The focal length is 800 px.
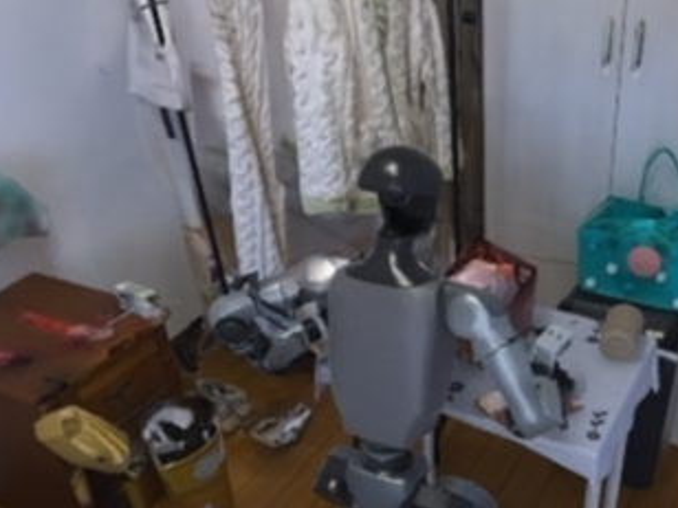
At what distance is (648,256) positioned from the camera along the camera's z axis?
1910mm

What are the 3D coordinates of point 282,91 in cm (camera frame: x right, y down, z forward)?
(-15.9, -47.4, 261.2)

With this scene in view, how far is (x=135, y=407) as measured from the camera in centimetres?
227.4

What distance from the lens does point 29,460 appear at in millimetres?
2173

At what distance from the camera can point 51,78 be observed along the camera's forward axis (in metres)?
2.615

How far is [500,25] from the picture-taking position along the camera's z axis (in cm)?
213.2

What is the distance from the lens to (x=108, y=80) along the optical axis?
110.08 inches

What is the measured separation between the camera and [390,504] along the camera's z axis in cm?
137.0

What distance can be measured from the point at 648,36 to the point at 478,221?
0.699m

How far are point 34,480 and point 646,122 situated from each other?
1879 mm

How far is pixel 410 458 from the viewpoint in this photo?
1384 millimetres

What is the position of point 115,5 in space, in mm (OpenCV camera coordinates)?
(-683, -746, 2782)
